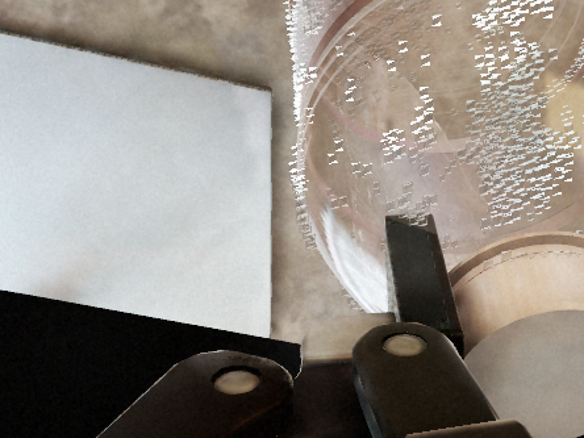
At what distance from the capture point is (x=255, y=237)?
1.804 ft

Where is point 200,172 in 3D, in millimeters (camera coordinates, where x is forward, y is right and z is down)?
(528, -42, -21)

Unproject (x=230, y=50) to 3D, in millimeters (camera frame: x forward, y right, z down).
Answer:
(496, -27, -73)

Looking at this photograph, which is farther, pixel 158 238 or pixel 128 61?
pixel 158 238

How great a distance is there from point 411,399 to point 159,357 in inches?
12.74

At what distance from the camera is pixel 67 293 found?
1.868 feet

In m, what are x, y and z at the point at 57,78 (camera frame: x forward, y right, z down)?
(0.498, -0.102, -0.061)

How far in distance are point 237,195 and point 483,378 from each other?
1.272ft

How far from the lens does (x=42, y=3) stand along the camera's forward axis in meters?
0.48

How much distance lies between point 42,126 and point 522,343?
0.39 meters

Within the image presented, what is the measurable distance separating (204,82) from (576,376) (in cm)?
36.4

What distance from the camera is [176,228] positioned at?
546 millimetres

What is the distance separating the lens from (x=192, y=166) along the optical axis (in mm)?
526

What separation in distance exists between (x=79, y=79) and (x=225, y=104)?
0.212ft

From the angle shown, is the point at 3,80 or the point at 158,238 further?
the point at 158,238

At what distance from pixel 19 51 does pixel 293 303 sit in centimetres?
18.7

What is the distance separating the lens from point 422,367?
0.12 m

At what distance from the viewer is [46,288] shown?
1.861 ft

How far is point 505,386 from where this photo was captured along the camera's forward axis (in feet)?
0.50

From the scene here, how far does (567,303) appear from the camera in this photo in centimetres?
14.6
